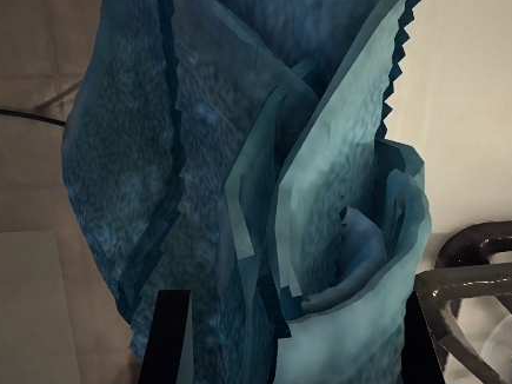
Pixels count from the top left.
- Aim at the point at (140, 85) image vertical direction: up
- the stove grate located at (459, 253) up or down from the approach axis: down
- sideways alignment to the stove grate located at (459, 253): right: 9.4 centimetres
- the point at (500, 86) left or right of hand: right
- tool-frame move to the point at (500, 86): right: 10.0 centimetres; down: 1.0 centimetres; forward: 18.8 centimetres
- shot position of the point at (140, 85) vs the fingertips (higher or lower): higher
